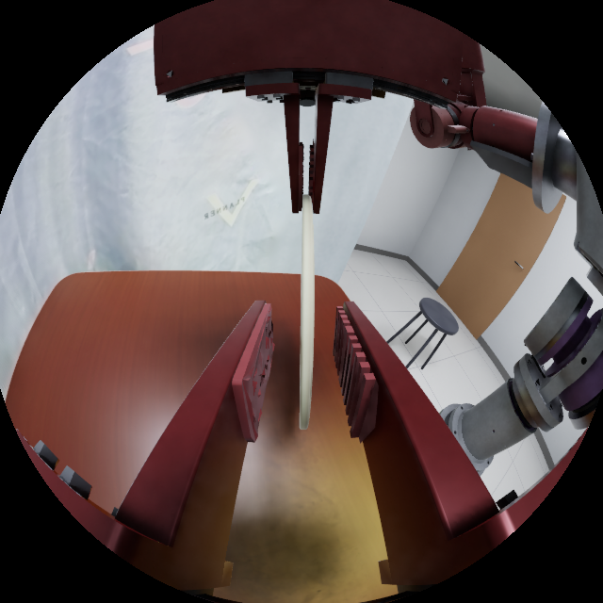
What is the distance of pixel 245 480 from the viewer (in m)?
0.148

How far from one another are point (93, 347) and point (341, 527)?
35.0 centimetres

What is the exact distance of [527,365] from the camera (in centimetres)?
16.2

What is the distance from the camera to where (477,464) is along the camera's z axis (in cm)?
18.9

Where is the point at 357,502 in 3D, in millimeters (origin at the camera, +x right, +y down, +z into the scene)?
(58, 207, 148)

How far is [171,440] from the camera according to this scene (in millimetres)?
22

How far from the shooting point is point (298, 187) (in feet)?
0.382

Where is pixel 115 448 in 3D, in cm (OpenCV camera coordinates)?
(-18.1, 14.3, 11.8)

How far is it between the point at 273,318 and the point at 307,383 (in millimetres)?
241

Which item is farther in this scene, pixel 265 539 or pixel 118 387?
pixel 118 387

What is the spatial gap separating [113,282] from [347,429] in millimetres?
419

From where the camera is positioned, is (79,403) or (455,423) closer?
(79,403)

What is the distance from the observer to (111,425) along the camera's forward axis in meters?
0.133

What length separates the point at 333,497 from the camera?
0.496 feet

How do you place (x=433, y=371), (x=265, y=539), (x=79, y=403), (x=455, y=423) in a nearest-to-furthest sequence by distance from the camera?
(x=265, y=539), (x=79, y=403), (x=455, y=423), (x=433, y=371)

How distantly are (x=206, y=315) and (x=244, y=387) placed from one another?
0.280m

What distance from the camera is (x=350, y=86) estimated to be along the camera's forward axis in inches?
2.57
